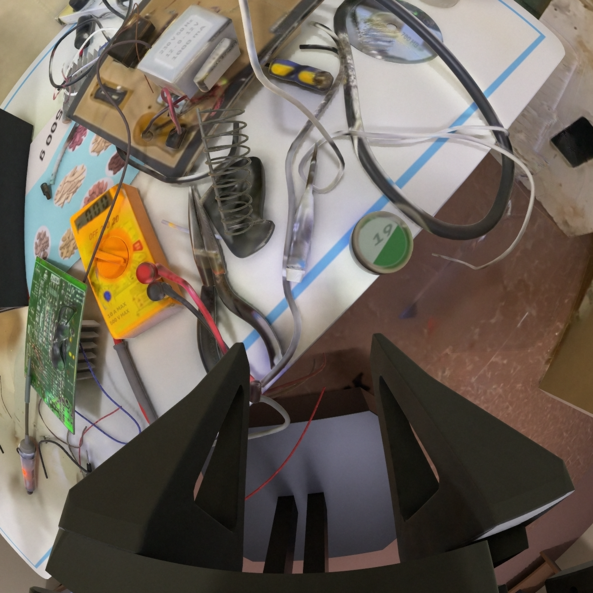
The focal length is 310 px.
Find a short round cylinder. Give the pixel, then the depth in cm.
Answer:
(389, 243), 22.7 cm

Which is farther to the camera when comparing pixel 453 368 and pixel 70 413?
pixel 453 368

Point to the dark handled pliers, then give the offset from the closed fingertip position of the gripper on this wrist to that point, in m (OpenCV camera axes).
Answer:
(211, 275), offset (-0.076, -0.037, 0.144)

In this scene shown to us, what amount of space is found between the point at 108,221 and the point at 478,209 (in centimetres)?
117.9

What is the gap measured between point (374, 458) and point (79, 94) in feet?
3.319

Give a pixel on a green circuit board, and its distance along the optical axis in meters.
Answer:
(61, 356), 0.228 meters

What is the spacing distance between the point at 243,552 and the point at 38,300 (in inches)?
43.75

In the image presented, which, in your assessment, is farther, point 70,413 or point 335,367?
point 335,367

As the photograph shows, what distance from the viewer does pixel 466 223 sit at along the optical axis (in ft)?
3.290

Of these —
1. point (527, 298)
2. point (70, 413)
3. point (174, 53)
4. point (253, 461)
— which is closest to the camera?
point (174, 53)

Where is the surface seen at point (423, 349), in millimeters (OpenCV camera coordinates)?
(454, 190, 1028)

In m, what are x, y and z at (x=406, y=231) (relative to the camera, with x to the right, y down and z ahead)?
(0.085, -0.051, 0.226)

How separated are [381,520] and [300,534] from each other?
0.276m

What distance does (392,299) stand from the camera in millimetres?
1030

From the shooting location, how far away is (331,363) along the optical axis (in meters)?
1.050

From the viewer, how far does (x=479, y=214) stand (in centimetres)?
99.7

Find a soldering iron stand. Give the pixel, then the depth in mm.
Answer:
[246, 186], 244 mm

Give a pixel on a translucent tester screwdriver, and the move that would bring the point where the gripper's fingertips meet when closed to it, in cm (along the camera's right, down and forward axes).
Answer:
(303, 233), offset (0.1, -6.9, 13.0)

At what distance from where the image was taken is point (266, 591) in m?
0.027

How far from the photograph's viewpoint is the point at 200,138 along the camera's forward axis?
0.238 metres

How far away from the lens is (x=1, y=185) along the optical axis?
23.1 centimetres

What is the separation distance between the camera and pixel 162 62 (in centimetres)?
16.9
